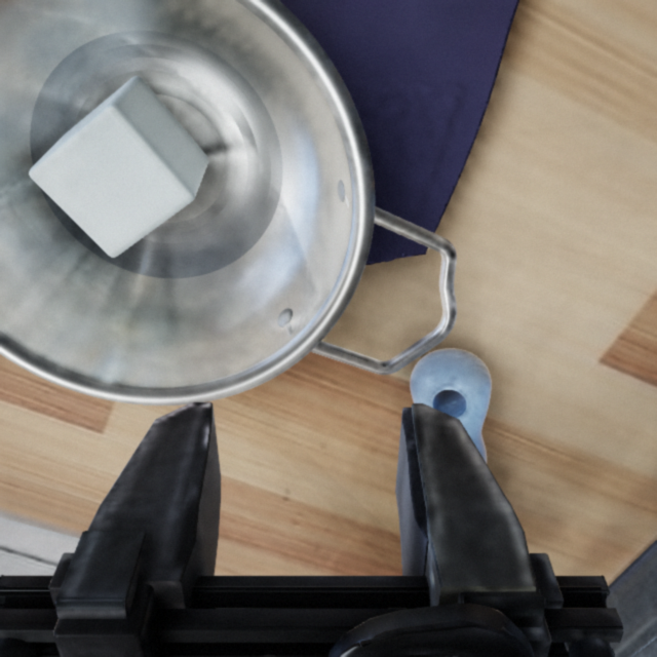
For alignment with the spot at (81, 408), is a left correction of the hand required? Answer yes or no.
yes
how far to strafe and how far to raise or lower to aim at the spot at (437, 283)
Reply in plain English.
Shift it 3.5 centimeters right and 0.7 centimeters up.
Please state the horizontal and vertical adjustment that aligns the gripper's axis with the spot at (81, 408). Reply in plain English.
Shift 7.4 centimeters left and 3.7 centimeters down.
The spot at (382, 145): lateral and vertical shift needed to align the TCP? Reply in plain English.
1.7 centimeters right and 5.0 centimeters up, roughly.
